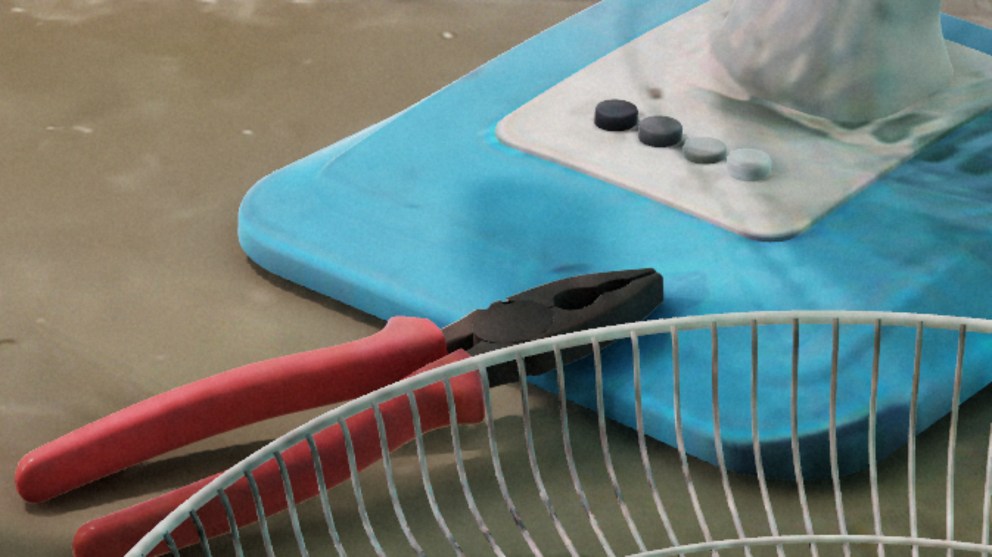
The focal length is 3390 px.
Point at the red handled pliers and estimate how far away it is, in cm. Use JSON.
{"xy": [472, 336], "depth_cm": 93.9}
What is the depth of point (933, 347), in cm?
96.2
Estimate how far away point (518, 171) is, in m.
1.03
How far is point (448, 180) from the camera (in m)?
1.03
